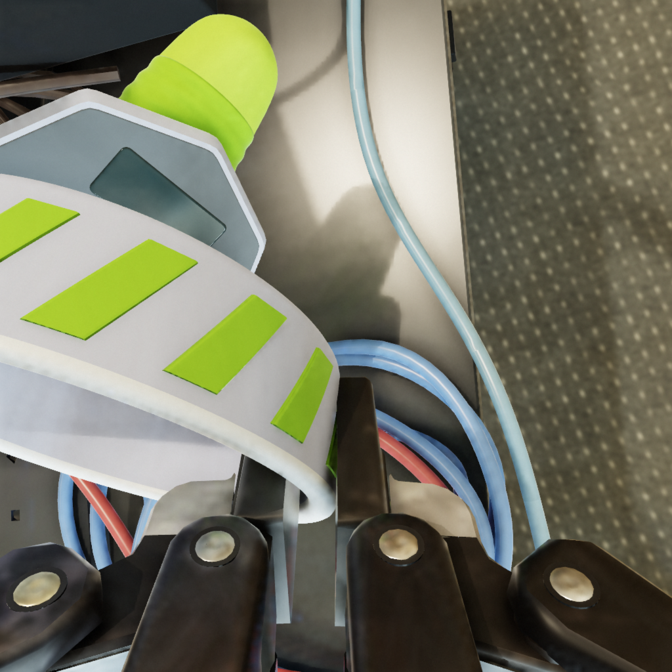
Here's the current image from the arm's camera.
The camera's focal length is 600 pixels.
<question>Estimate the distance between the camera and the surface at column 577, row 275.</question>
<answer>About 90 cm from the camera.</answer>
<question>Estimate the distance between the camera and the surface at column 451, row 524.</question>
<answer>About 8 cm from the camera.</answer>
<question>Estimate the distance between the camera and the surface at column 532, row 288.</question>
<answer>About 92 cm from the camera.</answer>
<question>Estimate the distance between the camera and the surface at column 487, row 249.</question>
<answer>About 94 cm from the camera.</answer>
